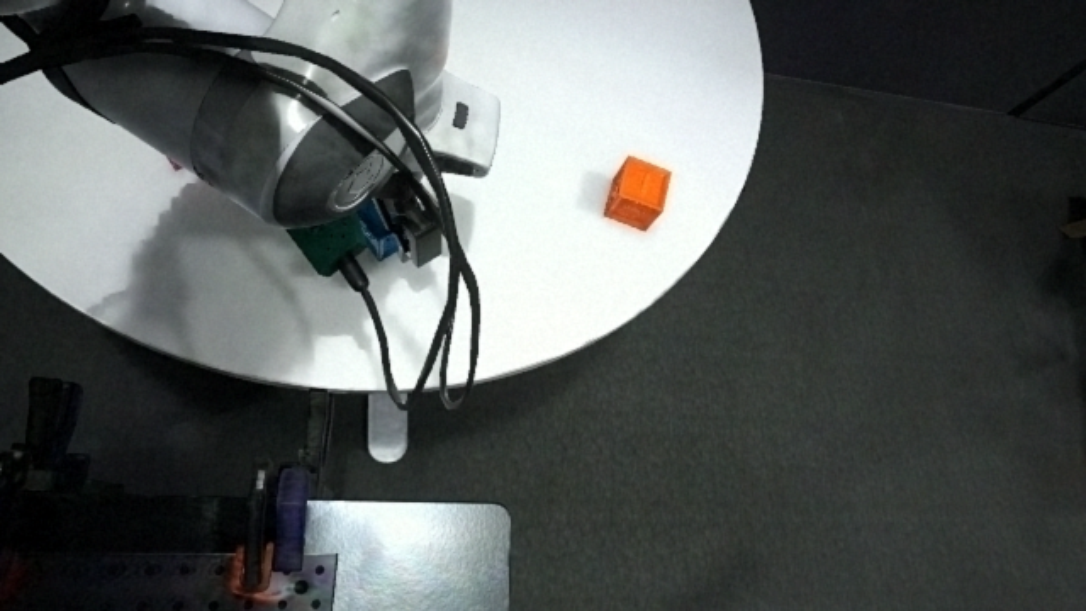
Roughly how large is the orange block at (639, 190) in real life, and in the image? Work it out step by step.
Physical size ≈ 7.3 cm
Edge pixels: (627, 223), (650, 163)
Apparent size = √((650 - 627)² + (223 - 163)²) = 64 px
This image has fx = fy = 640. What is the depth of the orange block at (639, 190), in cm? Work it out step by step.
Depth = focal length · physical size / apparent size = 640 · 7.3 / 64 = 73.0 cm
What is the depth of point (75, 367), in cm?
122.7
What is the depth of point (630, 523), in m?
1.378
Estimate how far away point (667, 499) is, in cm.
141.5
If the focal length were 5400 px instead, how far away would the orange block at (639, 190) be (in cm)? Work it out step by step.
Depth = focal length · physical size / apparent size = 5400 · 7.3 / 64 = 615.9 cm
